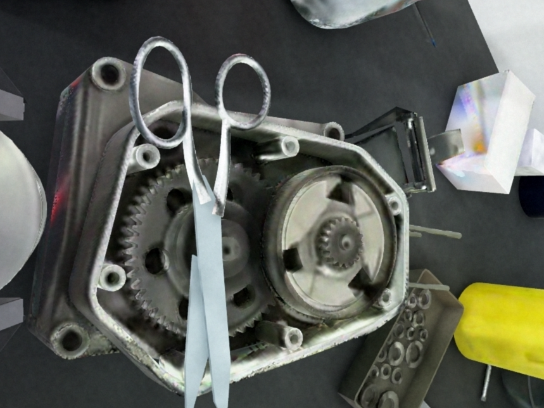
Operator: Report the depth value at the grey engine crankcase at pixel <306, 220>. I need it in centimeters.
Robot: 30.0 cm.
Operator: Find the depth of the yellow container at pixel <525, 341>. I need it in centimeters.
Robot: 51.5 cm.
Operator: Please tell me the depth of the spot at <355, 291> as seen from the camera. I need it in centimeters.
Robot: 32.4 cm.
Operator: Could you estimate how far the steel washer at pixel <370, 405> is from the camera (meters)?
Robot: 0.507 m.
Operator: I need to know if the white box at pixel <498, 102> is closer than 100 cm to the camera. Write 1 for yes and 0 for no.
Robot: 1
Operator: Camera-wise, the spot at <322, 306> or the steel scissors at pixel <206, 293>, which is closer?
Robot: The steel scissors at pixel <206, 293>.
